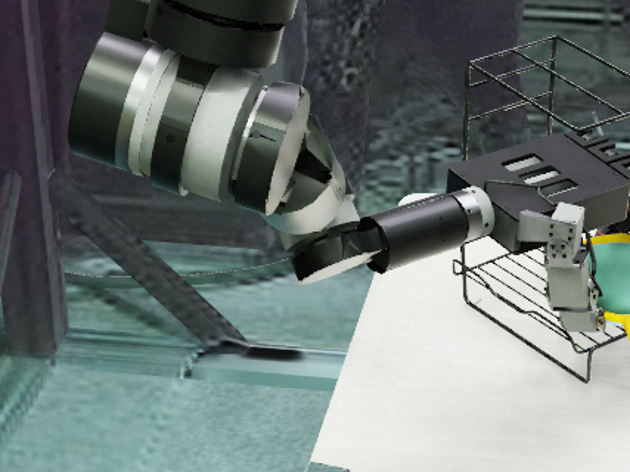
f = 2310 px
Question: If you measured from the camera, would point (x=192, y=127) or point (x=567, y=437) be closer?
Answer: Pretty sure it's point (x=192, y=127).

Question: Distance of point (x=629, y=261) from the lens?
Answer: The depth is 214 cm.

Question: What is the depth value of point (x=123, y=96)?
Answer: 166 cm from the camera.

Question: What's the camera depth reading for point (x=111, y=111)?
Answer: 166 cm, roughly.

Question: distance camera point (x=499, y=307)
Answer: That's 229 cm.

Question: How far are point (x=192, y=127) and point (x=567, y=437) from each other?
Answer: Estimated: 60 cm.

Question: Guess how far point (x=406, y=354) is from the lens.
Answer: I'd estimate 222 cm.

